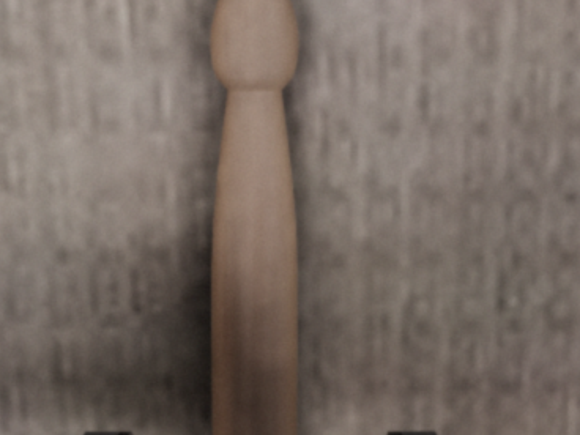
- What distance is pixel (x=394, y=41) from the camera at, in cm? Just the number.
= 17.6
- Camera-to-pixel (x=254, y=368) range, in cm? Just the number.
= 17.2
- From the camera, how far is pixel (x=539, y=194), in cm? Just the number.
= 18.2
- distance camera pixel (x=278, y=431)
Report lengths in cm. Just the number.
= 17.5
